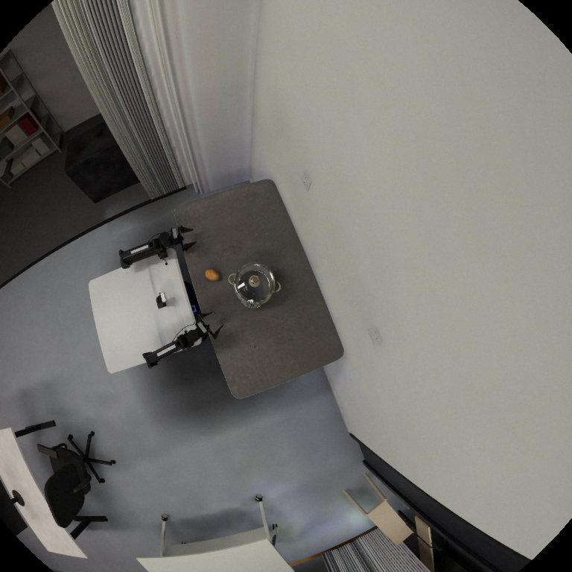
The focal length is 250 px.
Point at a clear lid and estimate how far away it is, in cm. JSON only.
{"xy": [254, 274], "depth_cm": 144.8}
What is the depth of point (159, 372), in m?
2.071
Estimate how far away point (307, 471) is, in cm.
203.5
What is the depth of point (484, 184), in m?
0.387
